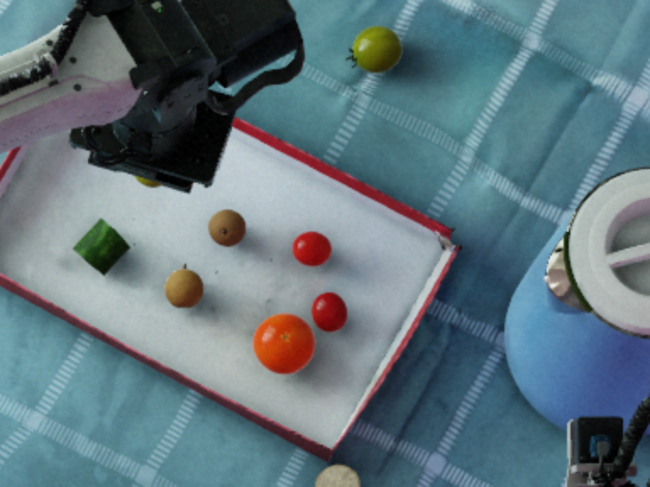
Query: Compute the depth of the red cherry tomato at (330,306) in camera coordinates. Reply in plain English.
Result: Estimated at 2.52 metres.
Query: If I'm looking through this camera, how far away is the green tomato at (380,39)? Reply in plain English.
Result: Looks like 2.57 metres.
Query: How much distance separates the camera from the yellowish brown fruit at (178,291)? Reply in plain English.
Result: The depth is 2.51 metres.
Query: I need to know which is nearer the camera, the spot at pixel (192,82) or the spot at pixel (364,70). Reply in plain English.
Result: Going with the spot at pixel (192,82).
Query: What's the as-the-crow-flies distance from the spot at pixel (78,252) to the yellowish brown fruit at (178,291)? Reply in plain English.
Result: Best guess: 0.08 metres.
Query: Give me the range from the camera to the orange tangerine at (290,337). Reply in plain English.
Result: That's 2.50 metres.
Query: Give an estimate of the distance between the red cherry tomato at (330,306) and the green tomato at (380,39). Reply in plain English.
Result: About 0.20 metres, straight-line.
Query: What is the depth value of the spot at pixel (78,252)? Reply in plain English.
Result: Approximately 2.52 metres.
